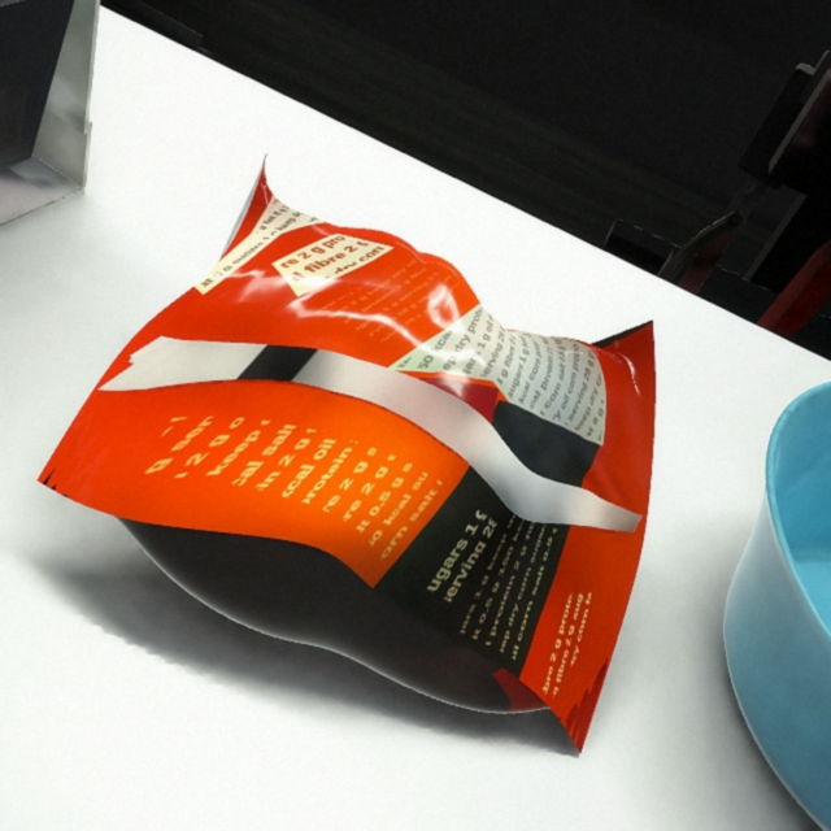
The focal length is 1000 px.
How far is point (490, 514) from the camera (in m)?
0.26
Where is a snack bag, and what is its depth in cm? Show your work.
Location: (494, 470)
Opposite edges: (134, 336), (639, 555)
Apparent size = sqrt((639 - 134)^2 + (555 - 336)^2) = 550 px
Actual size: about 15.2 cm
Distance = focal length * actual size / apparent size = 1000 * 15.2 / 550 = 27.6 cm
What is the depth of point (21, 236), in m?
0.35
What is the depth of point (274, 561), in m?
0.24
